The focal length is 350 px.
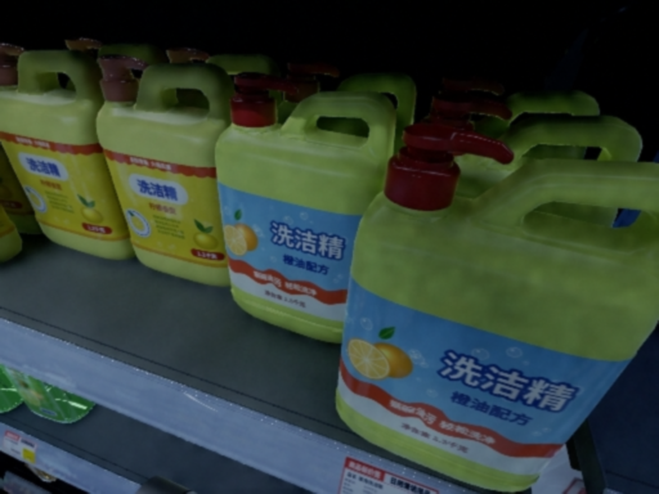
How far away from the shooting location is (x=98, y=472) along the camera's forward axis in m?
0.510

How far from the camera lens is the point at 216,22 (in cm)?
53.8

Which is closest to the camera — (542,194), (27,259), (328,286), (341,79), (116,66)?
(542,194)

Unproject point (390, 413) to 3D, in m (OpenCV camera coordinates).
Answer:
(0.039, 0.105, 0.224)

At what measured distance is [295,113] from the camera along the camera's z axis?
25.0cm

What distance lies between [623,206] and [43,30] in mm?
894

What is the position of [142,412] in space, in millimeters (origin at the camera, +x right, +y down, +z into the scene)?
(-160, 142, 304)

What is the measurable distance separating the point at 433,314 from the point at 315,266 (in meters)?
0.127

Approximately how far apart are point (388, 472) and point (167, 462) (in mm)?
418

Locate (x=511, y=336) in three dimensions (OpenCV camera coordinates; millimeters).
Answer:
(83, 41, 161)

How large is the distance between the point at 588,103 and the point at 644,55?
0.788 feet

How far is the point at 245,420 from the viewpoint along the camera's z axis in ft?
0.916

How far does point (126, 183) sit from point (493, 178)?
326mm

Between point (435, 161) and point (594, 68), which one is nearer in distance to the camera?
point (435, 161)

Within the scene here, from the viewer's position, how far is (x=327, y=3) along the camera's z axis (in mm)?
479

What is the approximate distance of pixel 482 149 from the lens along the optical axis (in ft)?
0.511

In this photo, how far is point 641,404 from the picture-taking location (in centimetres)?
23.6

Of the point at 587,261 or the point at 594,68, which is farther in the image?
the point at 594,68

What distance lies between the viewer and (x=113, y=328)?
0.343 m

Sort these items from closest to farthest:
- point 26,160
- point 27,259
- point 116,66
point 116,66 → point 26,160 → point 27,259

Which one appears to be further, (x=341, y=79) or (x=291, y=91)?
(x=341, y=79)

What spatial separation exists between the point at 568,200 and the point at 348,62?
44.4cm

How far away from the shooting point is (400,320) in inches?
7.15
